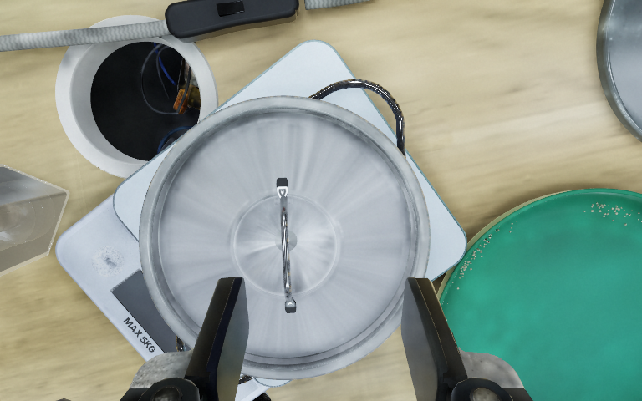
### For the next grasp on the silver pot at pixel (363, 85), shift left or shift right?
right

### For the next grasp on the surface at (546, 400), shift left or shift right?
right

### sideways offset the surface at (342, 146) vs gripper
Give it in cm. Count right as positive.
+0.8

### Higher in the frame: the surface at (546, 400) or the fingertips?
the fingertips

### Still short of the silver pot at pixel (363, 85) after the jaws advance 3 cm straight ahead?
yep

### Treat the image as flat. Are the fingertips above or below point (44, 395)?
above

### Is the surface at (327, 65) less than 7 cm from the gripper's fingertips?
nope

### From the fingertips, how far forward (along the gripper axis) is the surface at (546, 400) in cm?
8.9

